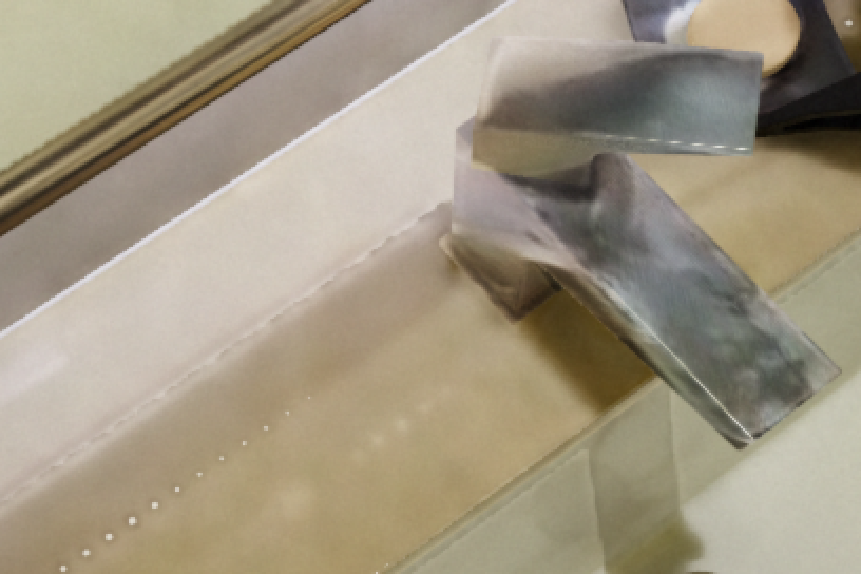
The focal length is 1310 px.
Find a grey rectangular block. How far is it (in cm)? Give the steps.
Location: (608, 87)
Edges: (479, 102), (755, 125)
Span in the image = sqrt((755 - 479)^2 + (125 - 102)^2) = 277 px
Real span: about 9.5 cm
Distance = focal length * real span / span in the image = 1310 * 9.5 / 277 = 44.9 cm
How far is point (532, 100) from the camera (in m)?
0.463
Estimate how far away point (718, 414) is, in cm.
45.3
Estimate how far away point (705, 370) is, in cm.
45.5
